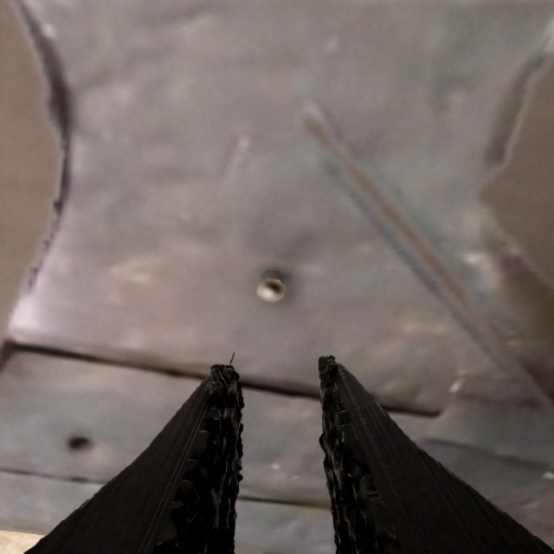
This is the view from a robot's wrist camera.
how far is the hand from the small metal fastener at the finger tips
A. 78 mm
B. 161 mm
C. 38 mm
C
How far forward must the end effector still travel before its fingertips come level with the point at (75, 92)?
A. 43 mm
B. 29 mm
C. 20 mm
A
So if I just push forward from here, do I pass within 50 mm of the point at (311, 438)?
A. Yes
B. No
B
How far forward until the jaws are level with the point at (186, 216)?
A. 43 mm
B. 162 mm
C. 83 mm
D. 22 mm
A
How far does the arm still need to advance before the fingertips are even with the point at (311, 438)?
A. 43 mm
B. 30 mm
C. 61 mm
A
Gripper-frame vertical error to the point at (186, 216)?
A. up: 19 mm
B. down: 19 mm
A
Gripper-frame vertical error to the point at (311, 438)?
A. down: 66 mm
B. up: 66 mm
A
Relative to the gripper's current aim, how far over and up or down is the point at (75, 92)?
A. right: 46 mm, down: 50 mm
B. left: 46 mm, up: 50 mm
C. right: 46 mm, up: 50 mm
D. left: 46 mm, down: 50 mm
B
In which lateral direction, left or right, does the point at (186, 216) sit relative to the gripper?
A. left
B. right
A
